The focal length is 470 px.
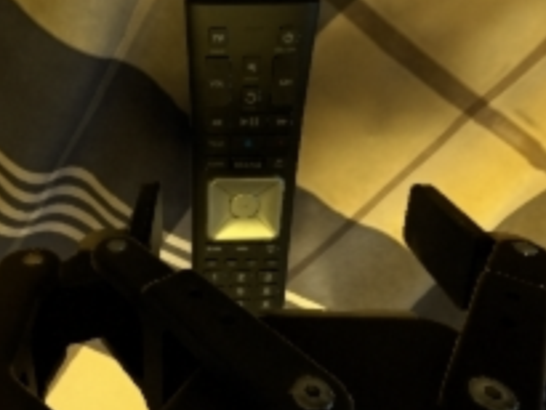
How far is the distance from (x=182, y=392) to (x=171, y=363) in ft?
0.06

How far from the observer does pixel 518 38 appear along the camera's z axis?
0.676 feet

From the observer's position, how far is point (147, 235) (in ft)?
0.39

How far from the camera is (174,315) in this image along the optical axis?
8.5 centimetres

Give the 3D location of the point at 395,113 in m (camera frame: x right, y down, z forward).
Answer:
(0.051, -0.044, 0.220)

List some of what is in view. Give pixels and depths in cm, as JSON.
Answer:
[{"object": "remote control", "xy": [259, 166], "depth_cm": 20.1}]

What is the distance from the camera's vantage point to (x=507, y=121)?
9.46 inches

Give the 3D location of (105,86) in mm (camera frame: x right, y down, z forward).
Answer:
(-77, -53, 191)

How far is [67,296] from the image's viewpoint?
0.10 metres

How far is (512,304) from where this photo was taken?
97mm

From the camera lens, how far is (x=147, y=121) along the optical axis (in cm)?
20.7

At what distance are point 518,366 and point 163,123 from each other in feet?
0.53

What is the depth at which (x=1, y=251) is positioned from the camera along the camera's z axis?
0.712ft
